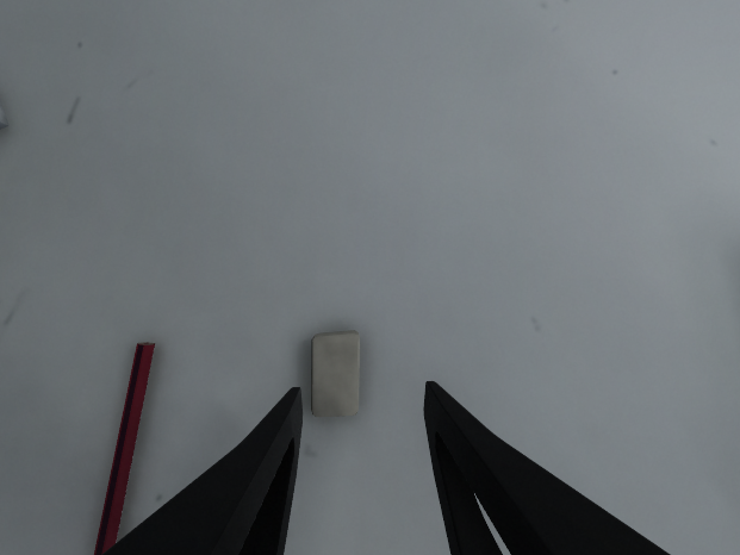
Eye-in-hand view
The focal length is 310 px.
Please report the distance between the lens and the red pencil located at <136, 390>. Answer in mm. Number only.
147
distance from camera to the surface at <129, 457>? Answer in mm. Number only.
148
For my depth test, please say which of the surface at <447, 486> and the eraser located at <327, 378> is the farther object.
eraser located at <327, 378>
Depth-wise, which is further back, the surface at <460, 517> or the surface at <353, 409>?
surface at <353, 409>
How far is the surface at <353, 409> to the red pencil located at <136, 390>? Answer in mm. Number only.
104
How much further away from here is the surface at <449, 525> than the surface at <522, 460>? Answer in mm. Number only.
22
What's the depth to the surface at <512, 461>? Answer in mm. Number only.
65
